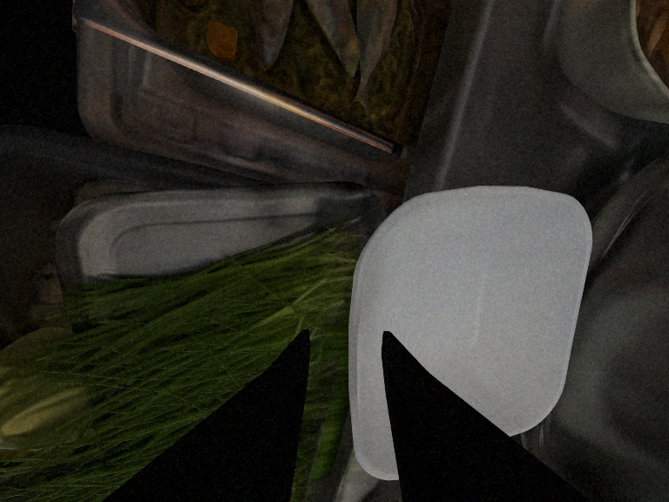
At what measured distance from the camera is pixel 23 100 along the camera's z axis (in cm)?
49.7

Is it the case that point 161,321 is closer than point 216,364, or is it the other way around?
point 161,321

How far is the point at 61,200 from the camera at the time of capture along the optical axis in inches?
10.20

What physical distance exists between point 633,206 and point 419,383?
213 millimetres

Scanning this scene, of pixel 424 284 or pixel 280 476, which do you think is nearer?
pixel 280 476

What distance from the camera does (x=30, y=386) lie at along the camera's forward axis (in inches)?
8.09

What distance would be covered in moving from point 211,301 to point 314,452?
26.0cm

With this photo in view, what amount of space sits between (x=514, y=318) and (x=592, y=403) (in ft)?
0.20

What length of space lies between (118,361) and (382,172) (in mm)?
372

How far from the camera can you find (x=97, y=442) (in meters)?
0.22

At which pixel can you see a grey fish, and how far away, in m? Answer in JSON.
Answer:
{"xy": [381, 33], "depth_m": 0.190}

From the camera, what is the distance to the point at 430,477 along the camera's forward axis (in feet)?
0.24

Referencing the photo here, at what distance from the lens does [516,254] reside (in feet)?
0.51

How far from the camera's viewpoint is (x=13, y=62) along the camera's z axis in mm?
483

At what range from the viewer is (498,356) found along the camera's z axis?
0.557ft

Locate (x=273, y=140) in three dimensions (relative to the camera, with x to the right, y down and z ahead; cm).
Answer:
(-7.6, -13.6, 28.4)

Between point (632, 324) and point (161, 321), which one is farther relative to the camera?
point (161, 321)

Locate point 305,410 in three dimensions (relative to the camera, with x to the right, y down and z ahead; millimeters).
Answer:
(-38, 206, 299)
